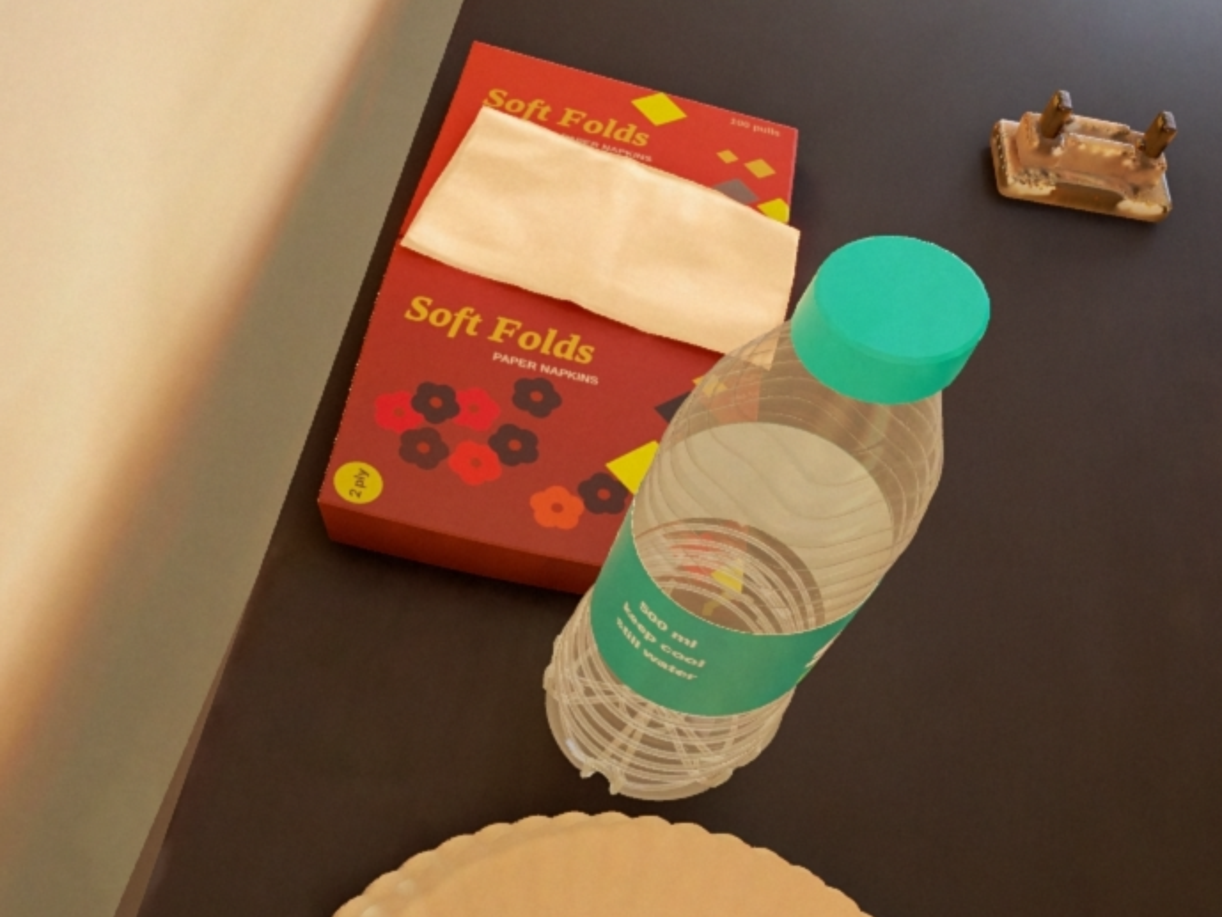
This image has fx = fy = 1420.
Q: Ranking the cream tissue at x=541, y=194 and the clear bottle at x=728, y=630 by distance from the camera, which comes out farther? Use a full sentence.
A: When the cream tissue at x=541, y=194 and the clear bottle at x=728, y=630 are compared by camera distance, the farther is the cream tissue.
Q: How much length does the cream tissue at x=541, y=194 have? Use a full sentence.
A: The length of the cream tissue at x=541, y=194 is about 5.2 inches.
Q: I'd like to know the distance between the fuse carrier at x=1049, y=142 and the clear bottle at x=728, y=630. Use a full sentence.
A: Measured in 3D, the distance from the fuse carrier at x=1049, y=142 to the clear bottle at x=728, y=630 is 13.3 inches.
